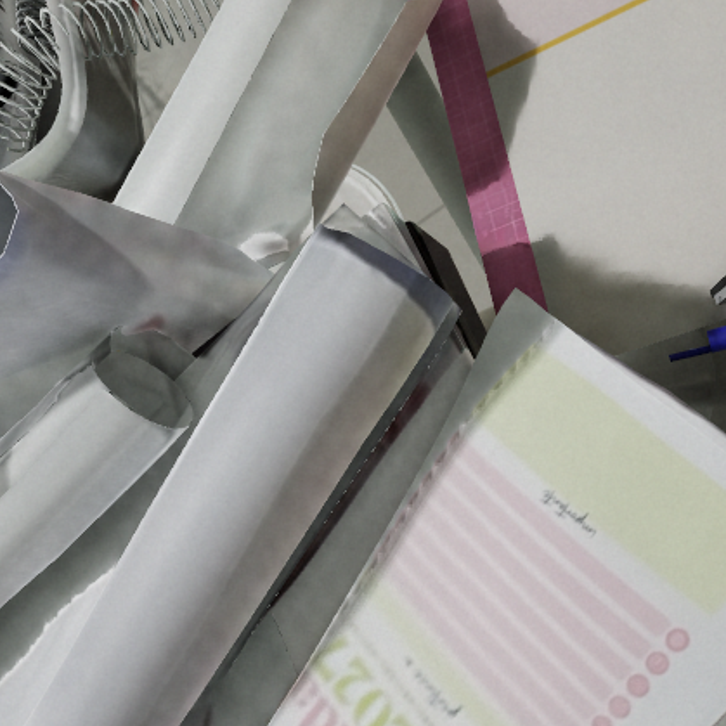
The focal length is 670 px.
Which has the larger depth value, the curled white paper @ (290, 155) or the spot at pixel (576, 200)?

the curled white paper @ (290, 155)

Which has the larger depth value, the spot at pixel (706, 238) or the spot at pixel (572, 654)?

the spot at pixel (706, 238)

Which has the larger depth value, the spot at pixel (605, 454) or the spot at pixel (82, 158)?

the spot at pixel (82, 158)

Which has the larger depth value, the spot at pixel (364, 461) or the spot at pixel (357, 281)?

the spot at pixel (364, 461)

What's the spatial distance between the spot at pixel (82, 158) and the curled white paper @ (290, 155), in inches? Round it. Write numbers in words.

five inches

